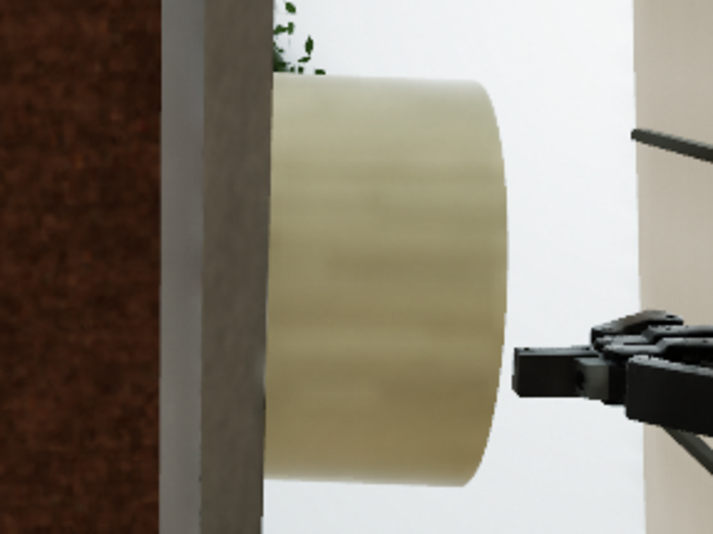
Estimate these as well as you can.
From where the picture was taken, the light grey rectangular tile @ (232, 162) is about 137 millimetres away.
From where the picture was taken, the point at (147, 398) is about 316 millimetres away.
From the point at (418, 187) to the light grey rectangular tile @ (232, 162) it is 80 millimetres.
